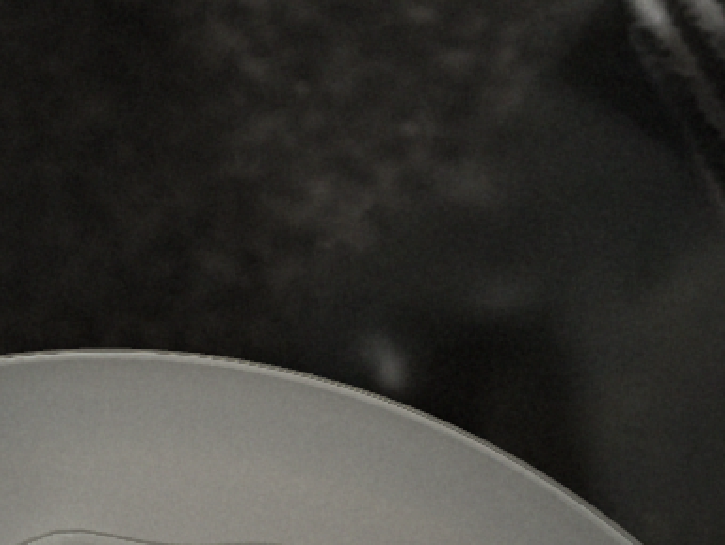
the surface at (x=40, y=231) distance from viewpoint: 22.0cm.
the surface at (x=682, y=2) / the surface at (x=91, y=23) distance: 8.2cm.
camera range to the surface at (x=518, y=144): 23.0cm.
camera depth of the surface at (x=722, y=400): 21.8cm.
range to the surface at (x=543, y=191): 22.7cm.
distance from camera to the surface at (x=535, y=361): 21.8cm.
